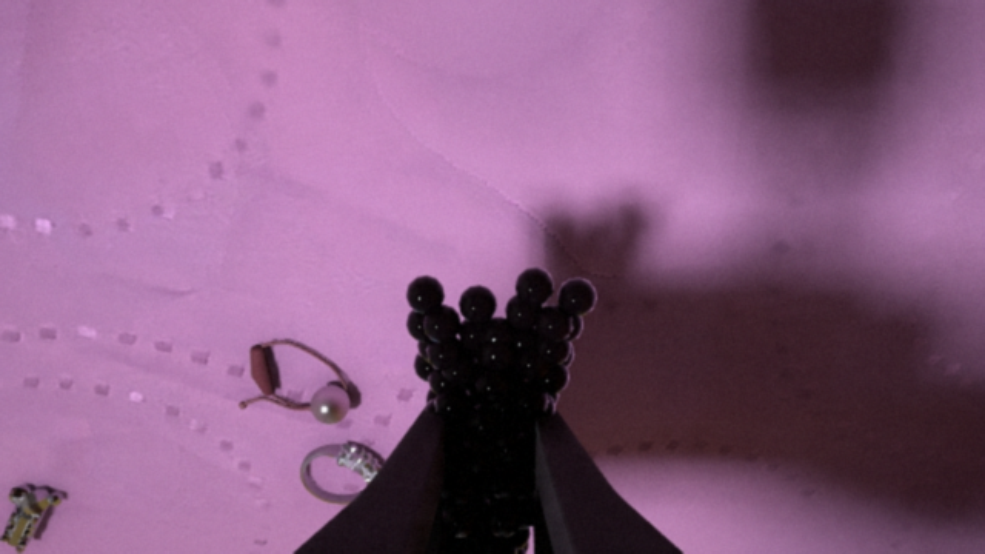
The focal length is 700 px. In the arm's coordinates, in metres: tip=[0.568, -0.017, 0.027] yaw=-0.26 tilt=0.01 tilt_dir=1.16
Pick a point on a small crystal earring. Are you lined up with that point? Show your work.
Small crystal earring: at (33, 503)
Spot straight below the gripper: (490, 277)
Offset right in the picture ≈ -0.129 m
Offset up in the picture ≈ -0.072 m
Picture right, in the arm's axes = (cos(yaw), sin(yaw)) = (cos(-0.26), sin(-0.26)) = (0.966, -0.257)
Picture up, in the arm's axes = (-sin(yaw), cos(yaw)) = (0.257, 0.966)
Move = offset right * picture right + offset up * picture up = -0.129 * (0.966, -0.257) + (-0.072) * (0.257, 0.966) = (-0.143, -0.036) m
Goal = tip + move = (0.568, -0.017) + (-0.143, -0.036) = (0.425, -0.053) m
Distance to move = sqrt((-0.143)^2 + (-0.036)^2) = 0.147 m
Lined up (within 0.02 m)? 0.147 >= 0.02, so no
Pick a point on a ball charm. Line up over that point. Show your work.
Ball charm: at (336, 405)
Spot straight below the gripper: (490, 277)
Offset right in the picture ≈ -0.039 m
Offset up in the picture ≈ -0.033 m
Picture right, in the arm's axes = (cos(yaw), sin(yaw)) = (cos(-0.26), sin(-0.26)) = (0.966, -0.257)
Picture up, in the arm's axes = (-sin(yaw), cos(yaw)) = (0.257, 0.966)
Move = offset right * picture right + offset up * picture up = -0.039 * (0.966, -0.257) + (-0.033) * (0.257, 0.966) = (-0.046, -0.022) m
Goal = tip + move = (0.568, -0.017) + (-0.046, -0.022) = (0.522, -0.039) m
Distance to move = sqrt((-0.046)^2 + (-0.022)^2) = 0.051 m
Lined up before moving (within 0.02 m)? 0.051 >= 0.02, so no
